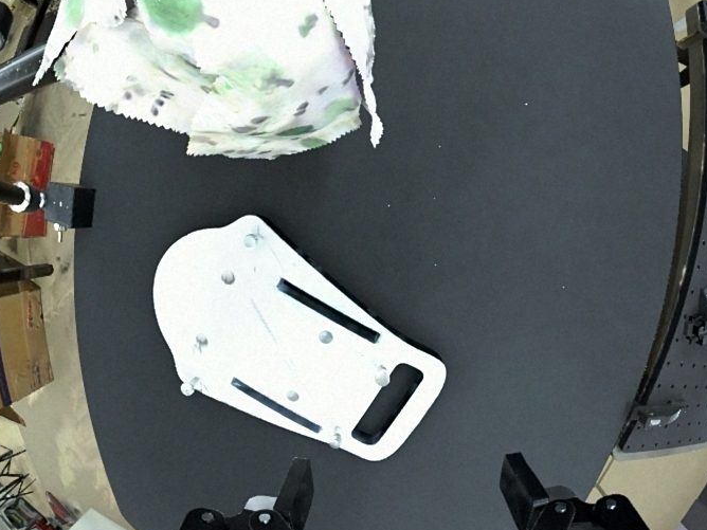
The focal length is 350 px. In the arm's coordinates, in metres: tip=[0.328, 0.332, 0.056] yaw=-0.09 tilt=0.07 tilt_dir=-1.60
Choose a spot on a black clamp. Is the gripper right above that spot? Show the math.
Black clamp: pixel (61, 197)
Going straight down, the gripper lands at: (399, 354)
Error right in the picture ≈ -0.366 m
Error up in the picture ≈ 0.138 m
Picture right, in the arm's axes = (cos(yaw), sin(yaw)) = (cos(-0.09), sin(-0.09)) = (0.996, -0.090)
Picture up, in the arm's axes = (-sin(yaw), cos(yaw)) = (0.090, 0.996)
Move = error right × picture right + error up × picture up = -0.366 × (0.996, -0.090) + 0.138 × (0.090, 0.996) = (-0.352, 0.170) m
Target = tip + move = (0.328, 0.332) + (-0.352, 0.170) = (-0.024, 0.502) m
Distance to move = √((-0.352)² + 0.170²) = 0.391 m
Lined up (within 0.02 m)? 0.391 ≥ 0.02, so no
